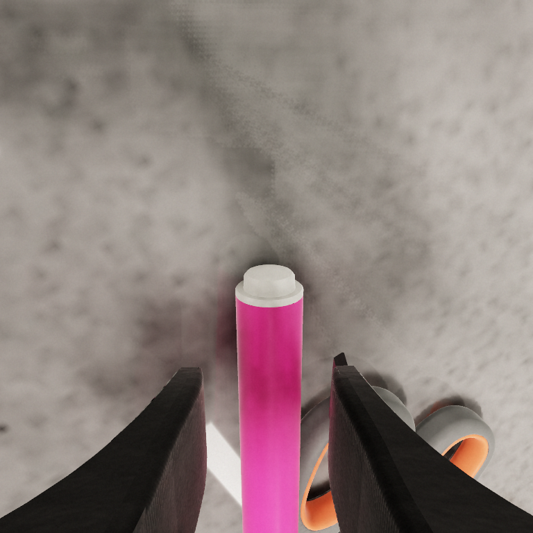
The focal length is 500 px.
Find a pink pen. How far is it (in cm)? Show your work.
Location: (263, 390)
Endpoints: (238, 398), (301, 398)
Span in pixels = 301 - 238 = 63 px
Real span ≈ 1.5 cm
Distance = focal length × real span / span in pixels = 500 × 1.5 / 63 = 11.9 cm
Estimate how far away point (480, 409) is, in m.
0.18
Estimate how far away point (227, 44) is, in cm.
9.7
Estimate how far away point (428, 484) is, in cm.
6.8
